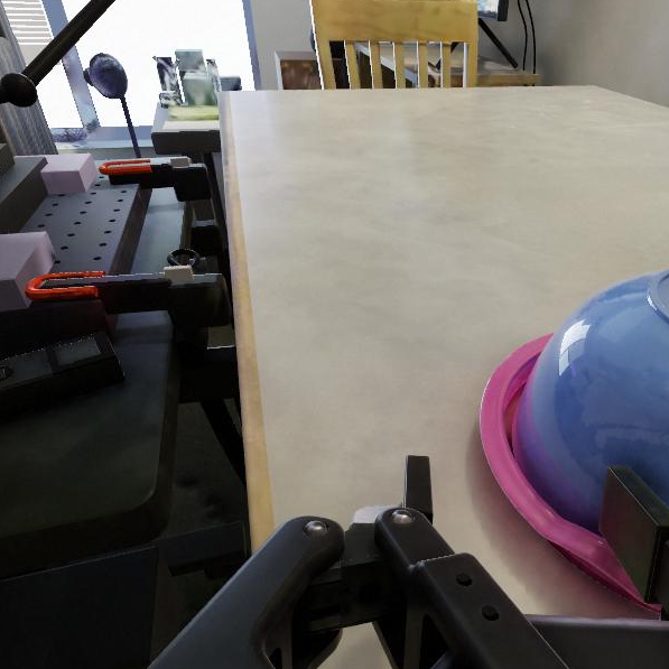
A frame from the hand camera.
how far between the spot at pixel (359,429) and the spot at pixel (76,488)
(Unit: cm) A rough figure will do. About 13 cm.
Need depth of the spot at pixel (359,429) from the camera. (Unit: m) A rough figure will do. Estimated at 0.24 m.
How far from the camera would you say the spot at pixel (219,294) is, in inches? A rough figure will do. I'd say 14 in.
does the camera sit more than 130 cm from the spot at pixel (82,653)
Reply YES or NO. NO.
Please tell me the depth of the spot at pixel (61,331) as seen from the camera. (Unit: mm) About 363 mm from the camera.
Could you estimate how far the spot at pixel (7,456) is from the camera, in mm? About 283 mm.
